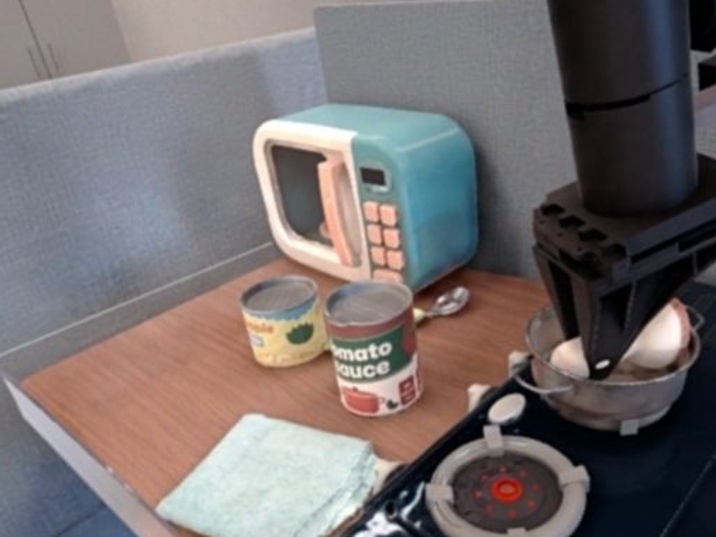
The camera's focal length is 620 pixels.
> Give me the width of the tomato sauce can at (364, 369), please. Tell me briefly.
Around 62 mm across.
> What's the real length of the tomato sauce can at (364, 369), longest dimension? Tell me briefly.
I'd say 105 mm.
